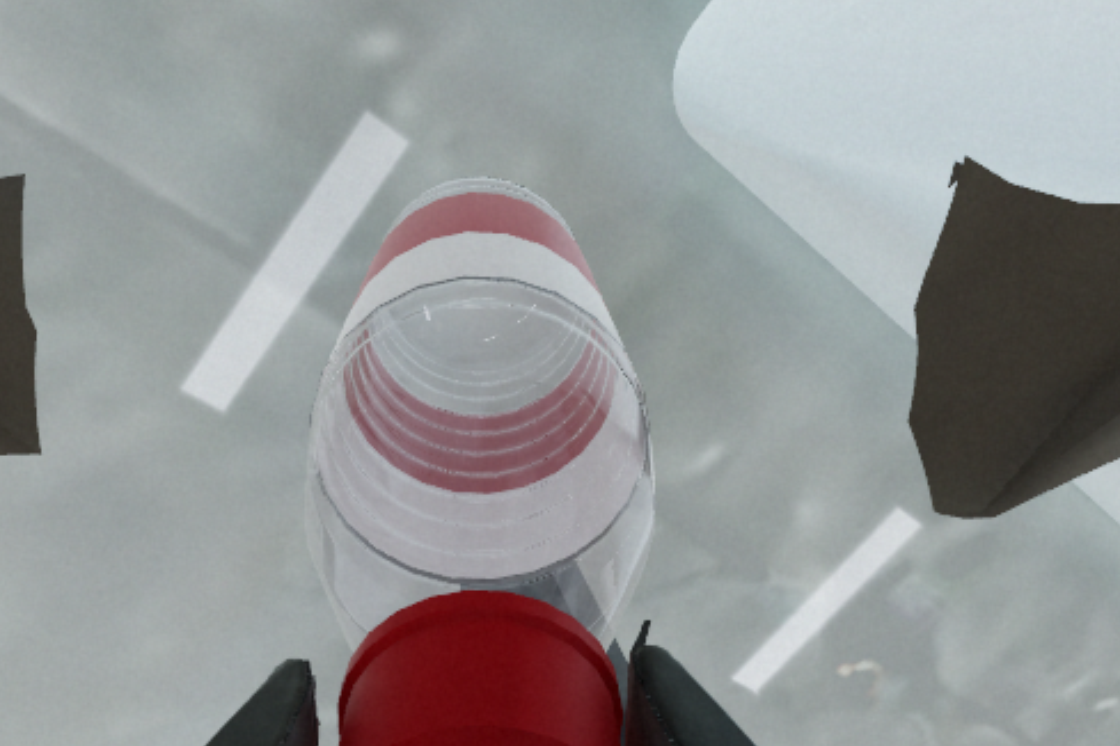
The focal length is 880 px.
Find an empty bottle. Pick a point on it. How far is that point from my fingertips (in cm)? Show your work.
Where the fingertips would meet: at (473, 690), depth: about 10.6 cm
Empty bottle: at (470, 369), depth: about 12.9 cm
Ahead = object depth - fingertip depth = 12.9 - 10.6 = 2.3 cm
Right of the fingertips: about -0.1 cm
Down from the fingertips: about -4.0 cm
Distance = sqrt(ahead^2 + right^2 + down^2) = sqrt(2.3^2 + (-0.1)^2 + (-4.0)^2) = 4.6 cm
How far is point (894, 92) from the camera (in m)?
0.217
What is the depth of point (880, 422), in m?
0.575
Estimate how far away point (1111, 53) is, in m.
0.147
